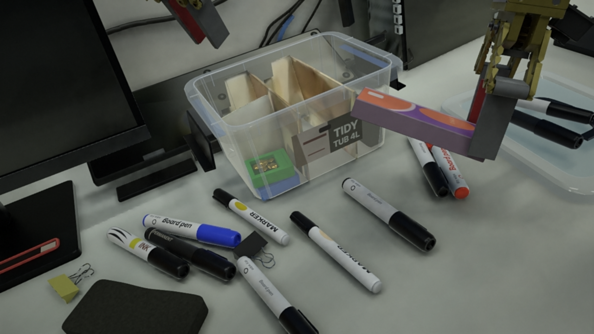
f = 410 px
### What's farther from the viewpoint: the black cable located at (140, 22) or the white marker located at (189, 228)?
My answer is the black cable.

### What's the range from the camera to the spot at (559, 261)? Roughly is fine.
The spot at (559, 261) sits about 15 inches away.

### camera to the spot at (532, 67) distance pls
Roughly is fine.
I'd estimate 12 inches.

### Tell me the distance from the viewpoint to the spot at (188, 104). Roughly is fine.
Somewhere near 24 inches.

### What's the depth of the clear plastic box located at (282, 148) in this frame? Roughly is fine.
18 inches or so.

